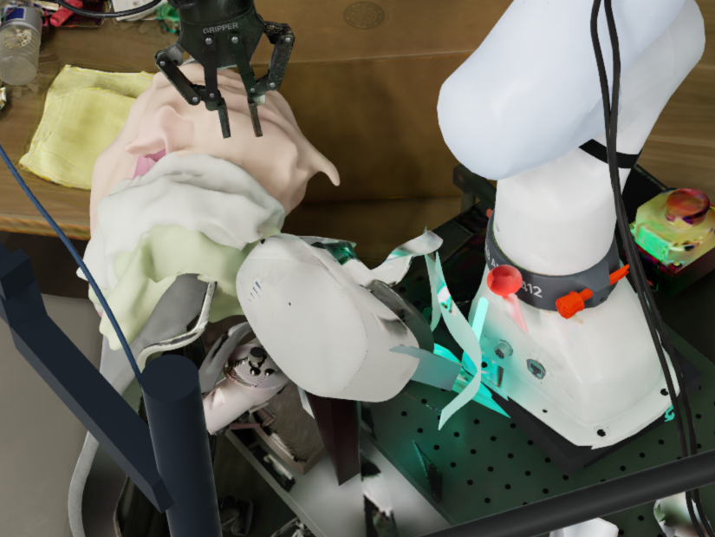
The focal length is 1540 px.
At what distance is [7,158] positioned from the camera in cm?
108.4

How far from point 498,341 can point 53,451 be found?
0.750 meters

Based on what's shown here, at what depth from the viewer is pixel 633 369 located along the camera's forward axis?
1.433 m

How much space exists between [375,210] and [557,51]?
0.909m

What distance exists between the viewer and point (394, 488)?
1.484 meters

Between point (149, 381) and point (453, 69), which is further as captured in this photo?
point (453, 69)

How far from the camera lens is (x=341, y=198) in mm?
2085

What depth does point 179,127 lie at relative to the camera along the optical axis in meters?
1.646

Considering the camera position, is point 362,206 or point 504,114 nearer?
point 504,114

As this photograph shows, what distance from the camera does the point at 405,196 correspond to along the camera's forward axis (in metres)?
2.091

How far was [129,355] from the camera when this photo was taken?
3.434 feet

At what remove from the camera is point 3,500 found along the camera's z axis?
1939mm

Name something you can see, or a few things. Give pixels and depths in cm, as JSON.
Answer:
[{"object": "stop button", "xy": [687, 222], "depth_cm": 158.7}, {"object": "white towel", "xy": [230, 191], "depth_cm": 159.1}, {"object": "white rounded shell", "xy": [314, 285], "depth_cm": 133.1}]

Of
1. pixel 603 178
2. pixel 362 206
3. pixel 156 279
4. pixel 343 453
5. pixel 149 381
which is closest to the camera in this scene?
pixel 149 381

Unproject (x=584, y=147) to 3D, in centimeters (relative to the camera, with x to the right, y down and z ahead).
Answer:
(19.6, -10.4, 133.7)

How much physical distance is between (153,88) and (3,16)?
64.7 cm

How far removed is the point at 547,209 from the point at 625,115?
11.5 cm

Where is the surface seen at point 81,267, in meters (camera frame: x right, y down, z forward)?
(-0.187, -0.001, 1.041)
